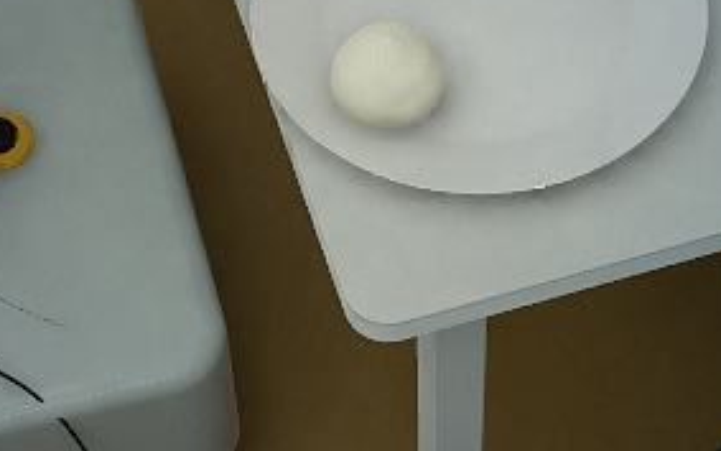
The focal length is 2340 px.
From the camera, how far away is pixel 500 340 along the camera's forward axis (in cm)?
236.2

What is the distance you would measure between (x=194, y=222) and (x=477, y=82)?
1.998ft

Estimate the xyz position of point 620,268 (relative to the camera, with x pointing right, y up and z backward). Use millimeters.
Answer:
(171, -28, -1540)

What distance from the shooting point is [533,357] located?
235.0 centimetres

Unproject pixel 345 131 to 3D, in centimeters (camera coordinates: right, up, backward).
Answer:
(-1.0, 6.4, -157.6)

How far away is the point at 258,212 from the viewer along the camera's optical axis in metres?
2.46

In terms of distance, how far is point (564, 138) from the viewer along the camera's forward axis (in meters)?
1.57

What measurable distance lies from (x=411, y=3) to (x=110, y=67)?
667 mm

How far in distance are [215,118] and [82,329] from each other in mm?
495

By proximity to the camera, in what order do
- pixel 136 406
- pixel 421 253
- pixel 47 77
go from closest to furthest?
1. pixel 421 253
2. pixel 136 406
3. pixel 47 77

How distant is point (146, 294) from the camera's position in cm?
210.8

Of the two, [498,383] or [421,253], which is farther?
[498,383]

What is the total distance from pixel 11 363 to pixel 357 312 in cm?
63.9

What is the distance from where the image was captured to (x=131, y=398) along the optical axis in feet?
6.76

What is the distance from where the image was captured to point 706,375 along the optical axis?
7.655ft

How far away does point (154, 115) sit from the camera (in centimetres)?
222.3

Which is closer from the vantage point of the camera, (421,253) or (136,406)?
(421,253)
